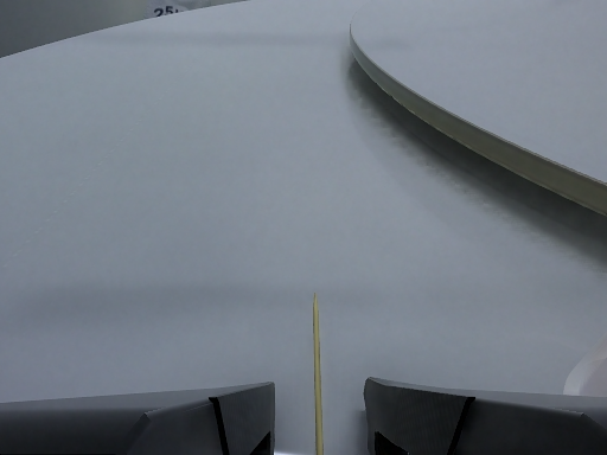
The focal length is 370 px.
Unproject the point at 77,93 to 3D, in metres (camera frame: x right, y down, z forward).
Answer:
(-0.168, -0.100, 0.280)

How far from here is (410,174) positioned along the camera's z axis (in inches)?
7.48

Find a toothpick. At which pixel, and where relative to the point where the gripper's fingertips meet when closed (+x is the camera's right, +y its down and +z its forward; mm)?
(317,316), offset (0, -16, 25)

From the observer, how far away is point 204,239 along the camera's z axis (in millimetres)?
153

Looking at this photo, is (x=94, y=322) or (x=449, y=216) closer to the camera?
(x=94, y=322)

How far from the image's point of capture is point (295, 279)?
0.448 feet

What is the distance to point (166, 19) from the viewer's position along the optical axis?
470 millimetres

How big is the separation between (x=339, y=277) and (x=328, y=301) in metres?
0.012

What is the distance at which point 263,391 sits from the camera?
71 millimetres

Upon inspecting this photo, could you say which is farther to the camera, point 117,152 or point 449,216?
point 117,152

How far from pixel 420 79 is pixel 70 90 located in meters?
0.253

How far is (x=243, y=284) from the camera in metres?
0.134

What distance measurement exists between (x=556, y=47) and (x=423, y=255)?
220mm

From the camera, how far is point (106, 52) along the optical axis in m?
0.360

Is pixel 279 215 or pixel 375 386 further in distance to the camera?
pixel 279 215

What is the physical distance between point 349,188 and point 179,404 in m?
0.155

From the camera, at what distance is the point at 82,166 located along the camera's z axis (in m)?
0.198

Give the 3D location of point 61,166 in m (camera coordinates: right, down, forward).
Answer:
(-0.128, -0.032, 0.198)
